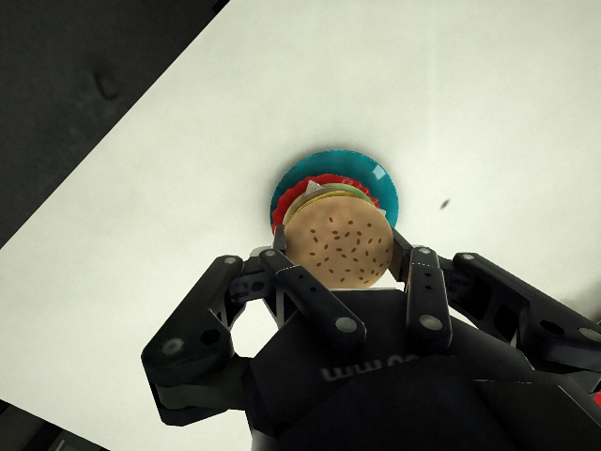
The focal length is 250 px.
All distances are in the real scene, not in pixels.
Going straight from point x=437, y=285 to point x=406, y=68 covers 0.147 m.
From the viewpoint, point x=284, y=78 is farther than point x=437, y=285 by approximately 0.072 m.
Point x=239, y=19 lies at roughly 0.149 m from the camera.
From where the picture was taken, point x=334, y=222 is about 0.131 m away.
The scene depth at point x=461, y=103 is 0.173 m.
